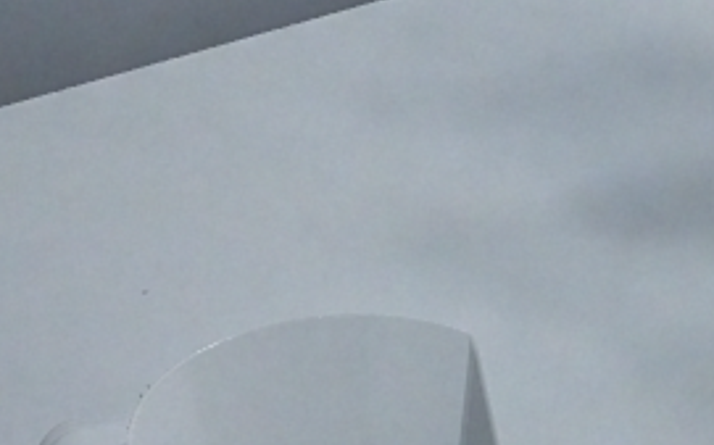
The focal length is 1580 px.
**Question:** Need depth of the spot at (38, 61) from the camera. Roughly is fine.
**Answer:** About 0.67m from the camera.

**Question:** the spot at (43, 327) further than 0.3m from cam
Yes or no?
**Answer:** yes

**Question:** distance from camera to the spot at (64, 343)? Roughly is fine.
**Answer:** Approximately 0.44m.

